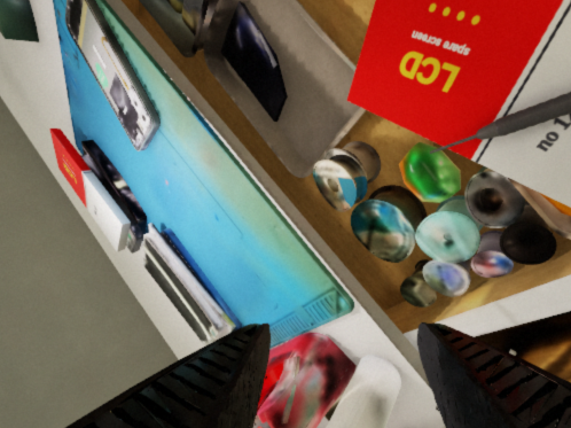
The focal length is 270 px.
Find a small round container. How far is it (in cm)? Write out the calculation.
Location: (501, 200)
Edge pixels: (470, 178), (514, 222)
Size in pixels = sqrt((514 - 470)^2 + (222 - 178)^2) = 62 px
Physical size: about 3.9 cm
Depth = focal length * physical size / size in pixels = 270 * 3.9 / 62 = 17.0 cm
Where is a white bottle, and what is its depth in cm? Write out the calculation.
Location: (365, 412)
Edge pixels: (338, 404), (386, 425)
Size in pixels = sqrt((386 - 338)^2 + (425 - 404)^2) = 52 px
Physical size: about 3.5 cm
Depth = focal length * physical size / size in pixels = 270 * 3.5 / 52 = 18.2 cm
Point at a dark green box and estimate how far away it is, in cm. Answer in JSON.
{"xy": [12, 8], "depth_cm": 33.6}
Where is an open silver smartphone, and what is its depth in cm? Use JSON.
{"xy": [138, 125], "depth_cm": 27.9}
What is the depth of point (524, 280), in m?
0.170
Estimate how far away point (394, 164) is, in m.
0.243
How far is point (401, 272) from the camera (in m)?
0.283
